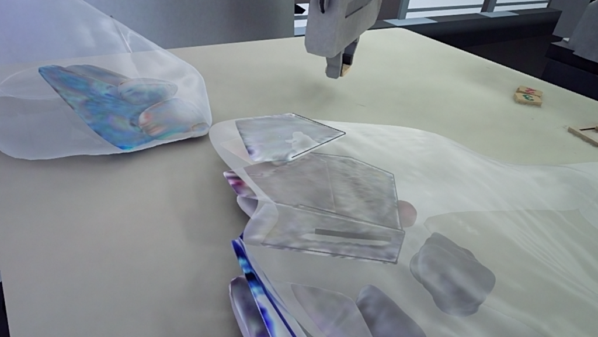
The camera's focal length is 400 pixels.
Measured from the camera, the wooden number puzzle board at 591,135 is 52.8 centimetres away.
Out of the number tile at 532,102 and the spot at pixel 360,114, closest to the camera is the spot at pixel 360,114.
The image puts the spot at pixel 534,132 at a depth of 52.4 centimetres.
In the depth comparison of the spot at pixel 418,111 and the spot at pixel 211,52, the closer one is the spot at pixel 418,111.
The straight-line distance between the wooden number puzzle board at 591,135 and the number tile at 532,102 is 9.8 centimetres.
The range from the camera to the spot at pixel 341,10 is 42.1 centimetres.
